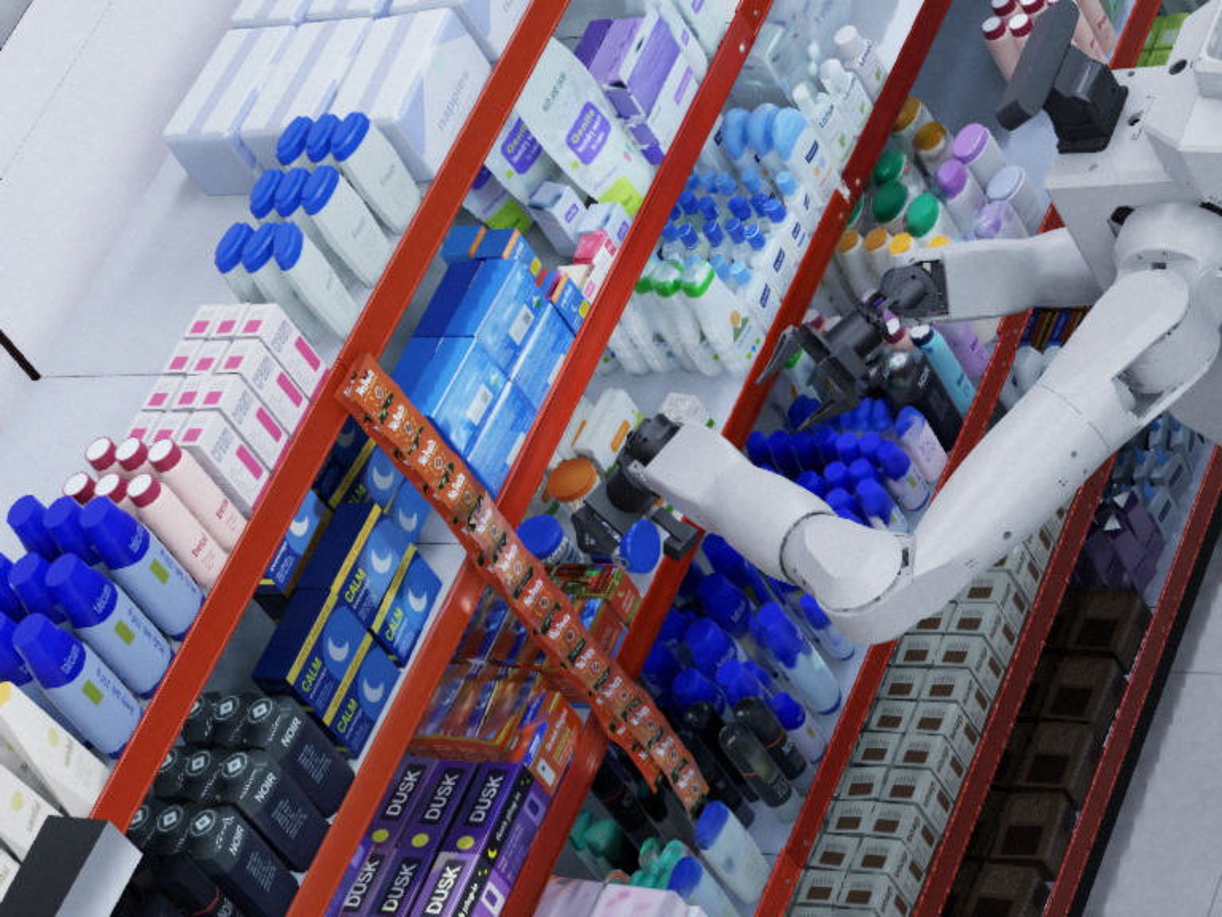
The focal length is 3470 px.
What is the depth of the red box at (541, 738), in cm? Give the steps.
True size ~ 8.0 cm
Edges: (514, 726), (571, 753)
Apparent size = sqrt((571 - 514)**2 + (753 - 726)**2) = 63 px
Distance from the camera = focal length * true size / apparent size = 3470 * 8.0 / 63 = 440.6 cm
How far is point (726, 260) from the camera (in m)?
4.661
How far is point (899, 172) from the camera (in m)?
4.980
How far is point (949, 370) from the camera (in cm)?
477.8
